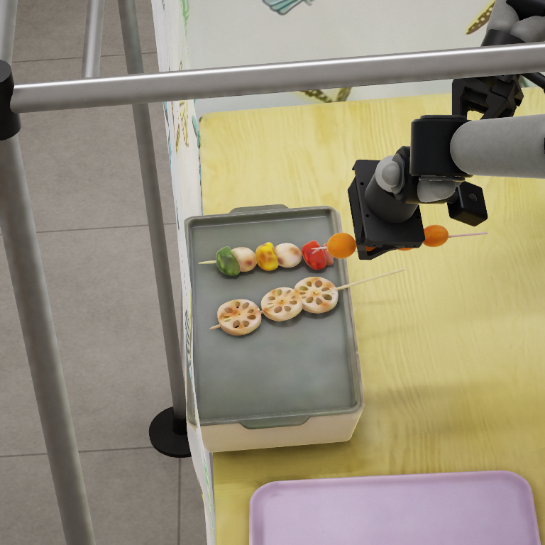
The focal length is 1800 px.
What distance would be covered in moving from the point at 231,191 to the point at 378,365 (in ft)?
1.278

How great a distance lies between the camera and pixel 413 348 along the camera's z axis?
2.171 meters

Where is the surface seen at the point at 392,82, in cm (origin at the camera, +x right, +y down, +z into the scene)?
(7.8, -12.4, 118.1)

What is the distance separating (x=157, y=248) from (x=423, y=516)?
3.201 feet

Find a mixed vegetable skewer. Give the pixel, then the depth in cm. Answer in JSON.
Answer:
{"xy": [233, 267], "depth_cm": 217.9}

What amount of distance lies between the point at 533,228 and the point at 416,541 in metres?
0.549

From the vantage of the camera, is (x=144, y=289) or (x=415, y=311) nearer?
(x=415, y=311)

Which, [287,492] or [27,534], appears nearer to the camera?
[287,492]

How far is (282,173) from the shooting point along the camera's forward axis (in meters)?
2.443

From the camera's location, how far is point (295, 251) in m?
2.186

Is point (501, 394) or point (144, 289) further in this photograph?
point (144, 289)

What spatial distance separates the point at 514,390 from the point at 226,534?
390 millimetres

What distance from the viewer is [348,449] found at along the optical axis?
2052 millimetres

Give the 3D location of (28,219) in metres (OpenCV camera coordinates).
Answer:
(-0.168, -0.036, 1.242)

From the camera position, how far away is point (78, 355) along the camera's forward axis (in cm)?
327.7

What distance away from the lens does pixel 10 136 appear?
118.9 cm

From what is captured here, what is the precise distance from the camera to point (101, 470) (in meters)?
3.060

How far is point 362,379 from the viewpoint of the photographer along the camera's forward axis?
2.136 m

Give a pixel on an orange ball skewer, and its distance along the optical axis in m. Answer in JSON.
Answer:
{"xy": [345, 244], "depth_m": 1.991}
